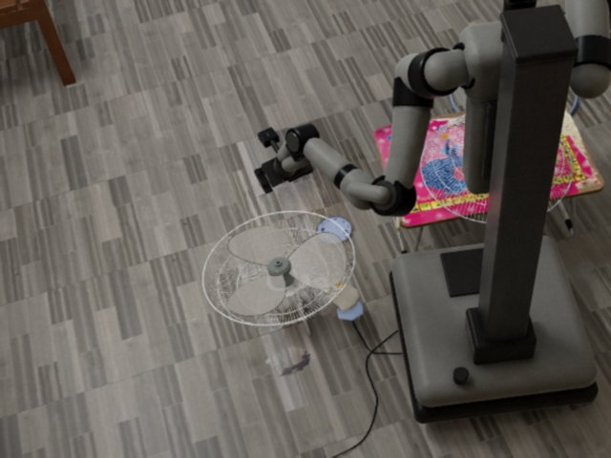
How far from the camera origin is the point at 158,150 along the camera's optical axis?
3239mm

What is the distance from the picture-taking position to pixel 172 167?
3.18 metres

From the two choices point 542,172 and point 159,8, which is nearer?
point 542,172

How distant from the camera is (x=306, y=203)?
302.0 cm

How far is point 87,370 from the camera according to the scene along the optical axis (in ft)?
8.86

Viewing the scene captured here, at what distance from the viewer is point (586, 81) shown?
1753 mm

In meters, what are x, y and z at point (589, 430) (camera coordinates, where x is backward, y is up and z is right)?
(-2.435, -0.539, 0.758)

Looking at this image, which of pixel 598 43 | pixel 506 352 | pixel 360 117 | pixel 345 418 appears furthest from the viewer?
pixel 360 117

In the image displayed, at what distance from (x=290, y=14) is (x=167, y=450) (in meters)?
1.87

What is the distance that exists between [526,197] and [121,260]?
4.964 feet

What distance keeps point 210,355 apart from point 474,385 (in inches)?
31.40

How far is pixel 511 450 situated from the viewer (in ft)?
7.94

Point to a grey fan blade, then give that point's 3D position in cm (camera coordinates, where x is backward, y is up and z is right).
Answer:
(325, 248), at (-259.6, -5.6, 5.6)

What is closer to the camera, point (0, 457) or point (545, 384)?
point (545, 384)

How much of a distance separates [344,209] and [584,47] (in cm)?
132.6

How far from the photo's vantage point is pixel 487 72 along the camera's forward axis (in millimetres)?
1779

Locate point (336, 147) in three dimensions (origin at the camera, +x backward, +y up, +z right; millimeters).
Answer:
(-3165, 283, 108)

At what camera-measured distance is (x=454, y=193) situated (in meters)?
2.55
